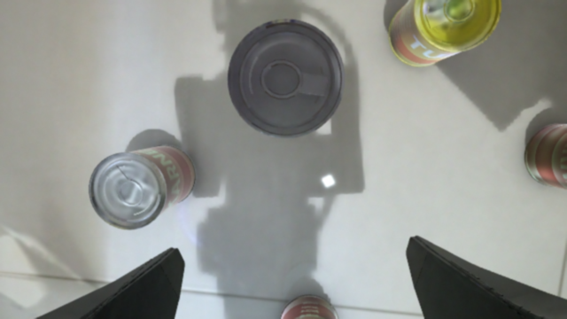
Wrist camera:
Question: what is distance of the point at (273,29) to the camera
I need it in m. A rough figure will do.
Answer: Estimated at 0.18 metres.

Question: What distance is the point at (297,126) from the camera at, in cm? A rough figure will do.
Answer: Roughly 18 centimetres.

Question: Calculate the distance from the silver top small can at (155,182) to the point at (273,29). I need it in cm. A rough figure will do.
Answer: Just about 14 centimetres.

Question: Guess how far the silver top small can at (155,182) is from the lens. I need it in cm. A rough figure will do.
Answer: 27 centimetres from the camera.

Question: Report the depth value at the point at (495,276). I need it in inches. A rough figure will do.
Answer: 4 inches or so.

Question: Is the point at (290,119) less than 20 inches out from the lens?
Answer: Yes

